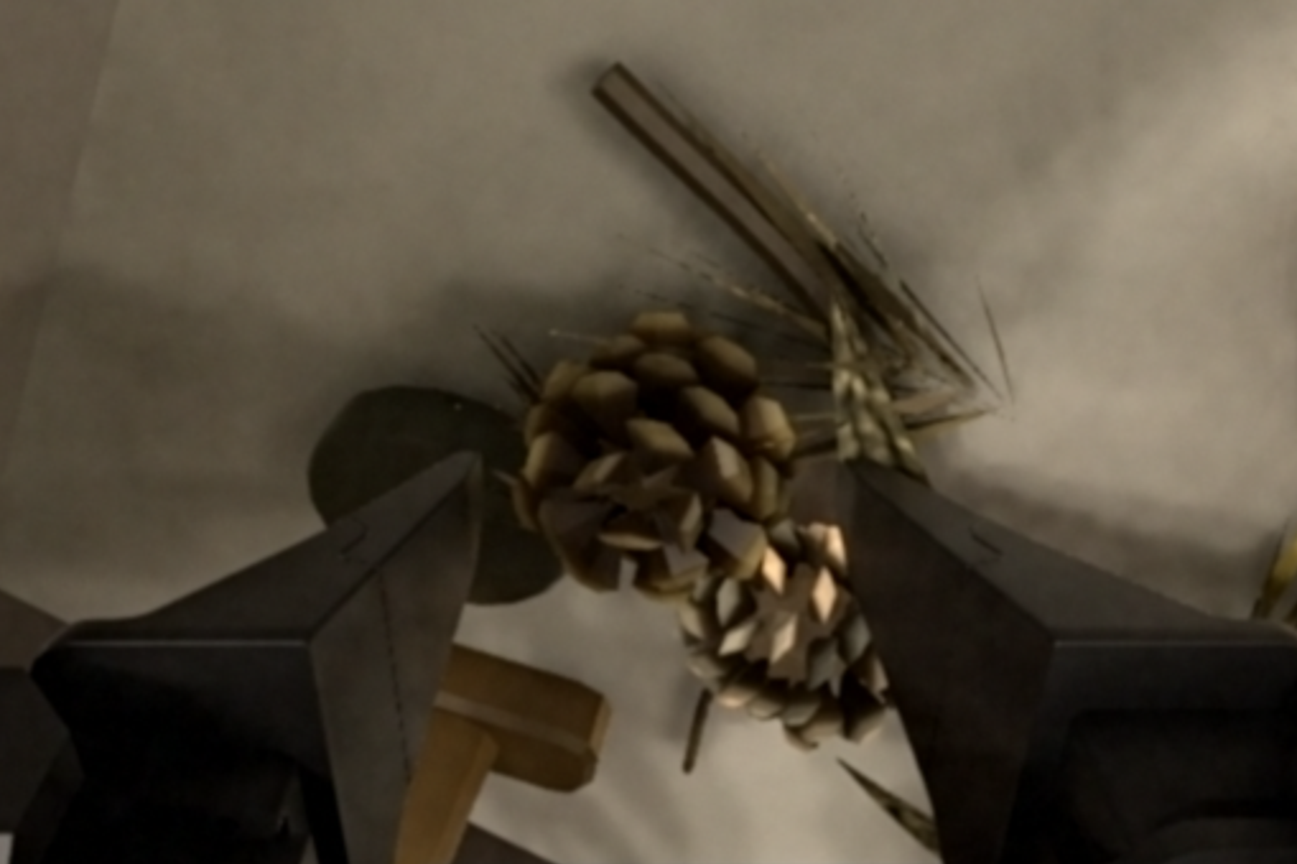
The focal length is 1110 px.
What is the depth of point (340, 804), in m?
0.12
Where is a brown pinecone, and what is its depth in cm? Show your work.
Location: (707, 452)
Edges: (586, 586), (730, 341)
Span in pixels = sqrt((730 - 586)^2 + (586 - 341)^2) = 284 px
Real span ≈ 4.7 cm
Distance from the camera = focal length * real span / span in pixels = 1110 * 4.7 / 284 = 18.4 cm
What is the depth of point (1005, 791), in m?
0.12
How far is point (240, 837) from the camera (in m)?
0.11
